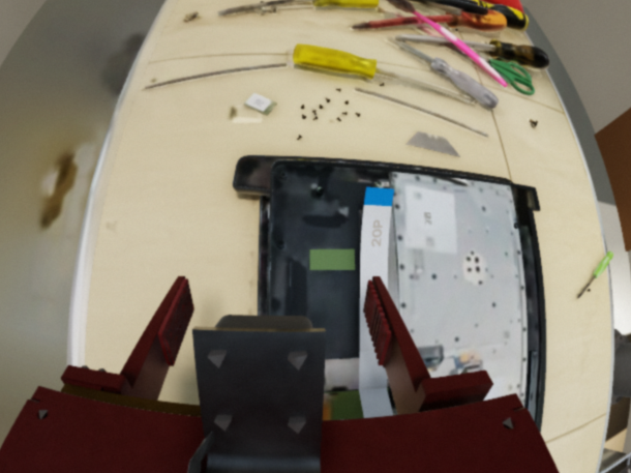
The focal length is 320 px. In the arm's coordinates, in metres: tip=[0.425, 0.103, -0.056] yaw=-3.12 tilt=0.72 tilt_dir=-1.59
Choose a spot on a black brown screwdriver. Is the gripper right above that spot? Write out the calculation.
Black brown screwdriver: at (526, 58)
Where the gripper would land: (278, 301)
Error right in the picture ≈ 0.323 m
Error up in the picture ≈ 0.299 m
Picture right, in the arm's axes = (cos(yaw), sin(yaw)) = (cos(-3.12), sin(-3.12)) = (-1.000, -0.022)
Picture up, in the arm's axes = (-sin(yaw), cos(yaw)) = (0.022, -1.000)
Move = error right × picture right + error up × picture up = 0.323 × (-1.000, -0.022) + 0.299 × (0.022, -1.000) = (-0.316, -0.306) m
Goal = tip + move = (0.425, 0.103) + (-0.316, -0.306) = (0.109, -0.203) m
Length of the move = √((-0.316)² + (-0.306)²) = 0.440 m
Lined up (within 0.02 m)? 0.440 ≥ 0.02, so no
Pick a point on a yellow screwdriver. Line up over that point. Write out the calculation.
Yellow screwdriver: at (339, 62)
Where the gripper would land: (278, 301)
Error right in the picture ≈ 0.056 m
Error up in the picture ≈ 0.218 m
Picture right, in the arm's axes = (cos(yaw), sin(yaw)) = (cos(-3.12), sin(-3.12)) = (-1.000, -0.022)
Picture up, in the arm's axes = (-sin(yaw), cos(yaw)) = (0.022, -1.000)
Move = error right × picture right + error up × picture up = 0.056 × (-1.000, -0.022) + 0.218 × (0.022, -1.000) = (-0.051, -0.219) m
Goal = tip + move = (0.425, 0.103) + (-0.051, -0.219) = (0.374, -0.116) m
Length of the move = √((-0.051)² + (-0.219)²) = 0.225 m
Lined up before the move (within 0.02 m)? 0.225 ≥ 0.02, so no
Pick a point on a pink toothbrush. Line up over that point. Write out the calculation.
Pink toothbrush: at (403, 2)
Where the gripper would land: (278, 301)
Error right in the picture ≈ 0.141 m
Error up in the picture ≈ 0.331 m
Picture right, in the arm's axes = (cos(yaw), sin(yaw)) = (cos(-3.12), sin(-3.12)) = (-1.000, -0.022)
Picture up, in the arm's axes = (-sin(yaw), cos(yaw)) = (0.022, -1.000)
Move = error right × picture right + error up × picture up = 0.141 × (-1.000, -0.022) + 0.331 × (0.022, -1.000) = (-0.134, -0.334) m
Goal = tip + move = (0.425, 0.103) + (-0.134, -0.334) = (0.291, -0.231) m
Length of the move = √((-0.134)² + (-0.334)²) = 0.360 m
Lined up before the move (within 0.02 m)? 0.360 ≥ 0.02, so no
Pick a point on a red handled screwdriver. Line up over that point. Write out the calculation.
Red handled screwdriver: at (452, 21)
Where the gripper would land: (278, 301)
Error right in the picture ≈ 0.222 m
Error up in the picture ≈ 0.346 m
Picture right, in the arm's axes = (cos(yaw), sin(yaw)) = (cos(-3.12), sin(-3.12)) = (-1.000, -0.022)
Picture up, in the arm's axes = (-sin(yaw), cos(yaw)) = (0.022, -1.000)
Move = error right × picture right + error up × picture up = 0.222 × (-1.000, -0.022) + 0.346 × (0.022, -1.000) = (-0.214, -0.351) m
Goal = tip + move = (0.425, 0.103) + (-0.214, -0.351) = (0.211, -0.248) m
Length of the move = √((-0.214)² + (-0.351)²) = 0.411 m
Lined up before the move (within 0.02 m)? 0.411 ≥ 0.02, so no
